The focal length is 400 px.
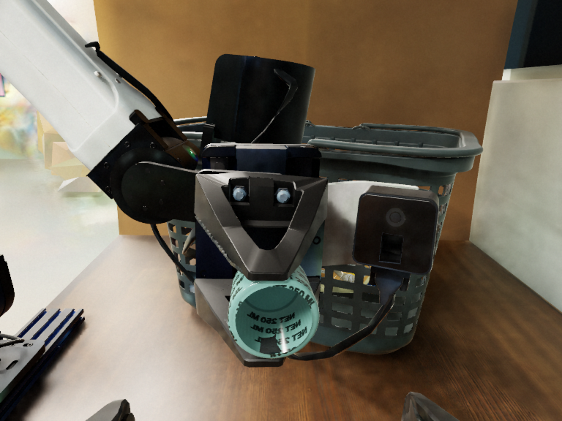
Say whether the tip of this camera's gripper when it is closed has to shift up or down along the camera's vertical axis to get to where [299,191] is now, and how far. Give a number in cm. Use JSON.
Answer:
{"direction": "up", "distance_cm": 5.6}

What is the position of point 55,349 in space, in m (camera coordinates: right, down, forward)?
(-0.289, 0.179, 0.519)

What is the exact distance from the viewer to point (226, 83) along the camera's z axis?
0.28 m

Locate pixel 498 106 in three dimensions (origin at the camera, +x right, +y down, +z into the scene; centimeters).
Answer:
(44.9, -21.5, 83.5)

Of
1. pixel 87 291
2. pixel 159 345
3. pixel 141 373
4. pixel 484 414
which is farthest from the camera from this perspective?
pixel 87 291

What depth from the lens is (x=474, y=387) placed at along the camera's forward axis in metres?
0.48

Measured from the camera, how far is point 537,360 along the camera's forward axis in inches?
20.78

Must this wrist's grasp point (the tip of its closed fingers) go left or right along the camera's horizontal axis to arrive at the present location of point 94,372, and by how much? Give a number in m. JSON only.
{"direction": "left", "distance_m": 0.223}

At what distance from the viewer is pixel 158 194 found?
281 millimetres

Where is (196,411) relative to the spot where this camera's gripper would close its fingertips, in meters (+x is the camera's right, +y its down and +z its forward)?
(-0.088, 0.168, 0.341)

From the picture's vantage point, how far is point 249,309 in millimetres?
174

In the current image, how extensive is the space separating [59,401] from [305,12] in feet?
2.51

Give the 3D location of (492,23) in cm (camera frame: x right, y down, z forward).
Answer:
(42.9, -37.9, 81.9)

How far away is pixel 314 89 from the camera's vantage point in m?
0.86

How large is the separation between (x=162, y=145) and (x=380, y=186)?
150mm

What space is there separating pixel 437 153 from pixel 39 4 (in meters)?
0.34

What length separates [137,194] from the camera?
28.1 cm

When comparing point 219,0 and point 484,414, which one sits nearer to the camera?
point 484,414

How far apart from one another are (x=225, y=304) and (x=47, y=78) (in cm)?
20.6

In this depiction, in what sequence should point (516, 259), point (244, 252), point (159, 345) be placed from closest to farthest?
point (244, 252) → point (159, 345) → point (516, 259)

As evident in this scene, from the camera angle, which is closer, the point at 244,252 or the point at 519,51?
the point at 244,252

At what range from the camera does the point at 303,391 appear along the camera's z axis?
46.5 cm

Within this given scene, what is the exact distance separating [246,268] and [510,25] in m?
0.92

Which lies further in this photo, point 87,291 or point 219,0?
point 219,0

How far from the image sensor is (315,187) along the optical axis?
194mm

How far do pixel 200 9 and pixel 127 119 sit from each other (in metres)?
0.63

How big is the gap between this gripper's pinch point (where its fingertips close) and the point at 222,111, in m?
0.23
